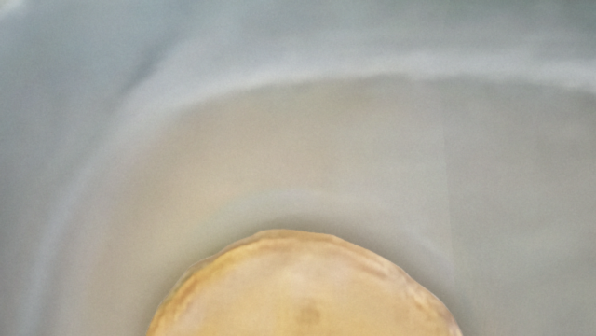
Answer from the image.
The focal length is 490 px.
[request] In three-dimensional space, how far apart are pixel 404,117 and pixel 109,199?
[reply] approx 8.2 centimetres
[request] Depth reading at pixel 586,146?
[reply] About 12.9 centimetres.
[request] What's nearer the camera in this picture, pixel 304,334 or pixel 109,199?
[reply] Pixel 304,334, it seems.
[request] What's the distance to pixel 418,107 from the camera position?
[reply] 13.3 centimetres from the camera.
